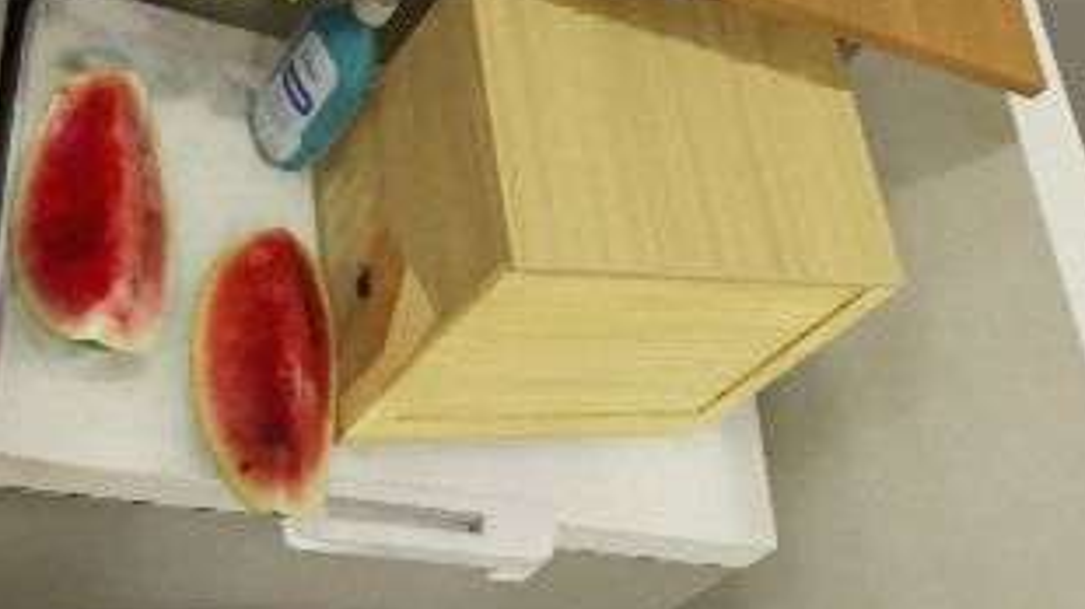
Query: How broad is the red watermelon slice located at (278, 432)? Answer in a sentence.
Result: In reality, the red watermelon slice located at (278, 432) is 0.13 m wide.
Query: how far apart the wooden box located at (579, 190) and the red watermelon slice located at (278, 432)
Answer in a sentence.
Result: The distance of the wooden box located at (579, 190) from the red watermelon slice located at (278, 432) is about 0.33 m.
